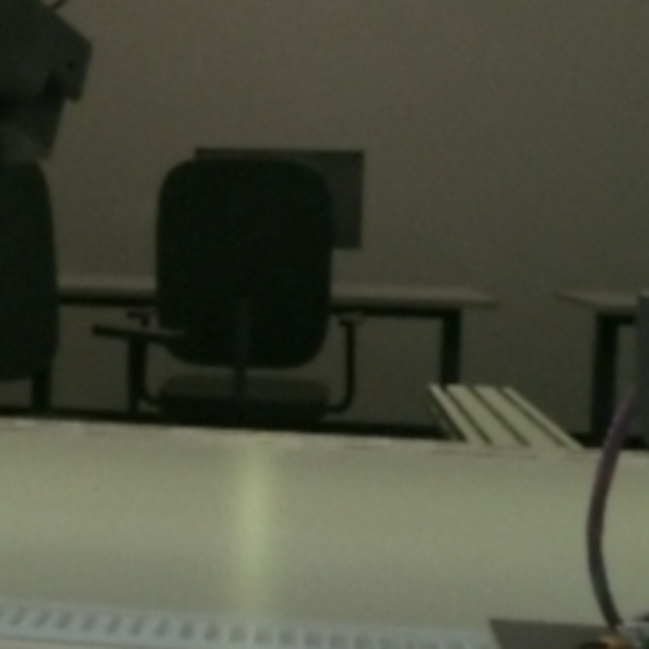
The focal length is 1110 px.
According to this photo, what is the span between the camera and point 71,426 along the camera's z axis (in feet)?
2.994

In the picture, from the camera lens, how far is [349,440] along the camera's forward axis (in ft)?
3.033

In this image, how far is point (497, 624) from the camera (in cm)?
49.6

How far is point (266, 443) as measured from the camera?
895 millimetres
